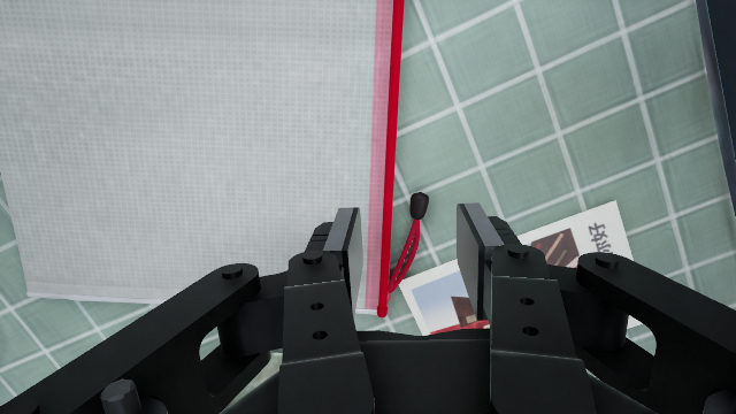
### Can you tell how far the surface at (x=382, y=232) is from the camera?
11.5 inches.

### Can you tell how far the surface at (x=657, y=197) is from the camera?
11.2 inches.

### Can you tell how far the surface at (x=122, y=22) is from the camera?
10.0 inches.

### Can you tell how far the surface at (x=528, y=77) is from the camera?
10.3 inches.

### Can you tell how far the surface at (x=705, y=235) is from the camera?
11.5 inches.

### Can you tell how far the surface at (x=273, y=260) is from the camera?
11.9 inches.

### How much distance separates the camera from the surface at (x=718, y=298)?
12.1 inches.

### Could you tell me how far apart the surface at (x=528, y=77) and the surface at (x=705, y=235) really are?
6.1 inches.

